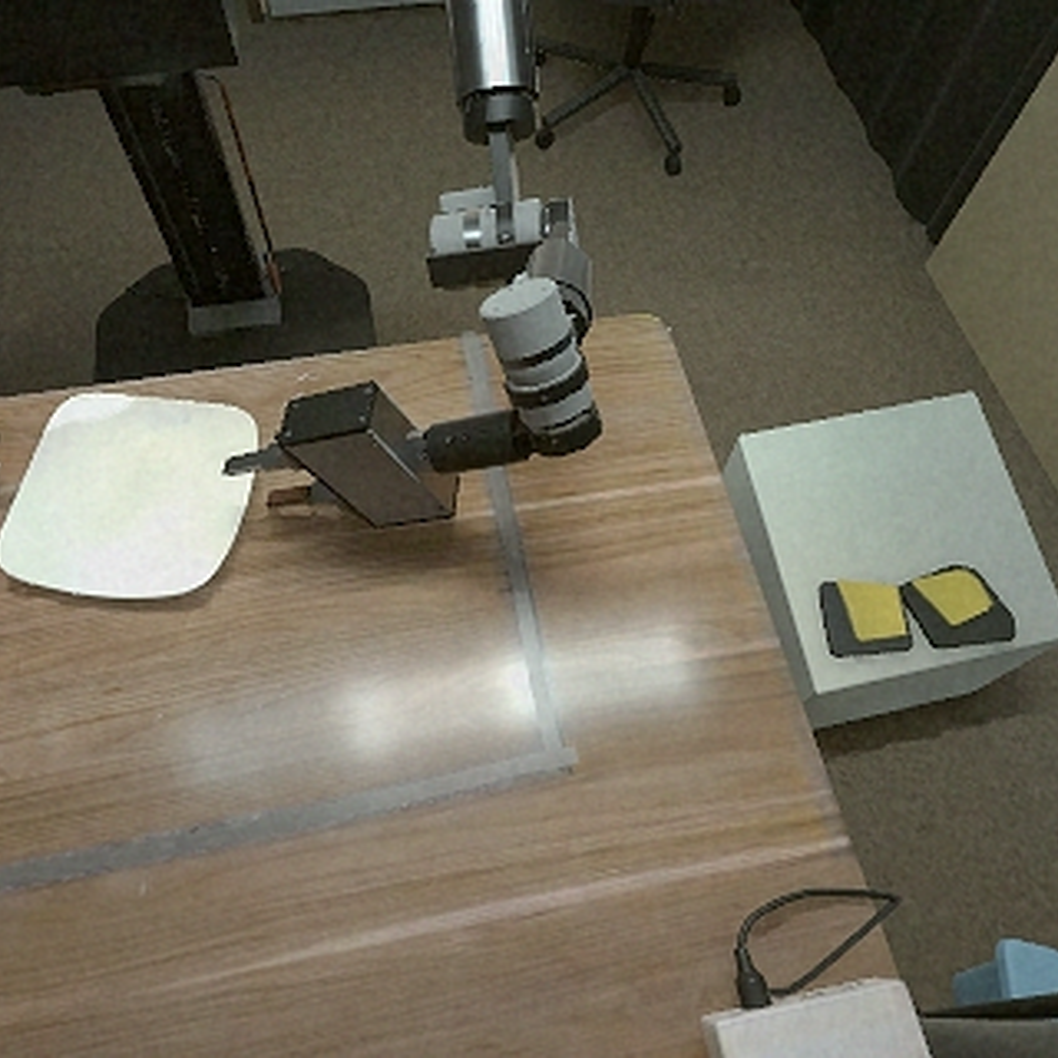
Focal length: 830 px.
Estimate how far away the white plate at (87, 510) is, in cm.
78.9
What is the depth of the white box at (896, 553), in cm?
152.6
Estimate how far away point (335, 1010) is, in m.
0.60
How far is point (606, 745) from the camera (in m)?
0.70
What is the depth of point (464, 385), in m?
0.87
